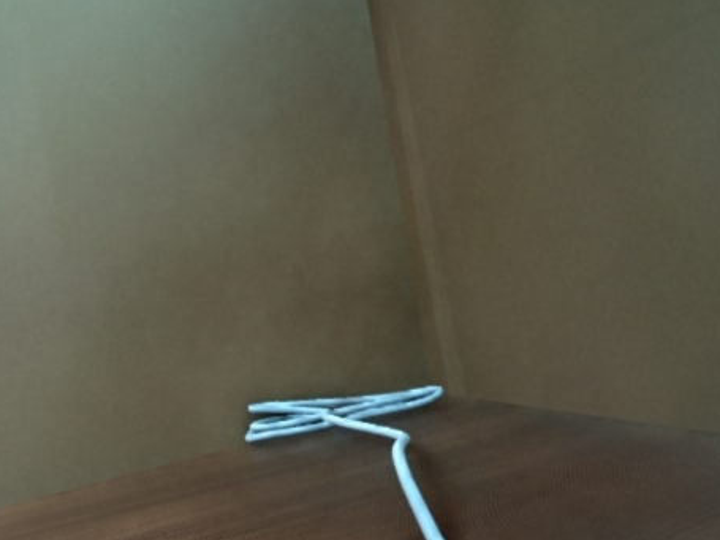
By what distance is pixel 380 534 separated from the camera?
1.202ft

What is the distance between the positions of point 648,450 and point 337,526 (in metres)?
0.208

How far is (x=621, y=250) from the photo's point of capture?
50.4 cm

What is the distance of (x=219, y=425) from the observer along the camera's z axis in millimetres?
671

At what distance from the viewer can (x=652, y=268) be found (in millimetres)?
481

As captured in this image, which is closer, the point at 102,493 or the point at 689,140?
the point at 689,140

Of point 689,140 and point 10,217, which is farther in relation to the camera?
point 10,217

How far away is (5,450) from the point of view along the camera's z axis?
0.586m

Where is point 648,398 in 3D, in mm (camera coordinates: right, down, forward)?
(212, 94, 500)

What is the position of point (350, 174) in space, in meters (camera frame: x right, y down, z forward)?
(-0.011, -0.108, 0.763)

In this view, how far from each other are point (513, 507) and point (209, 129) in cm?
48.8

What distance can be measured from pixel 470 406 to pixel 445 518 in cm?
30.5

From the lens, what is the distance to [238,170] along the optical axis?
70.5 cm

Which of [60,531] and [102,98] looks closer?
[60,531]

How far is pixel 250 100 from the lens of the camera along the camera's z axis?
719 millimetres

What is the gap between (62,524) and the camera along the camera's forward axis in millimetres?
483

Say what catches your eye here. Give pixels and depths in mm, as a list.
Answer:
- white power cord (377,407): 701 mm

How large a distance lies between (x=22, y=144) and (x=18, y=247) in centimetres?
9.6
